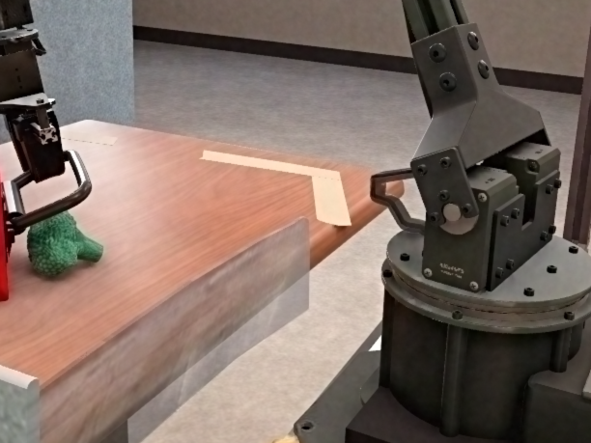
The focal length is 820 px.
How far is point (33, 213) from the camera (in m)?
0.534
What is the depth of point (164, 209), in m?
0.699
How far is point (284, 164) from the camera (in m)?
0.838
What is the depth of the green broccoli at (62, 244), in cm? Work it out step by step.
Real span ~ 4.0 cm
Edge pixels: (29, 259), (84, 235)
Span in the image = sqrt((84 - 29)**2 + (259 - 235)**2) = 60 px
Depth = focal length * real span / span in the image = 820 * 4.0 / 60 = 54.7 cm
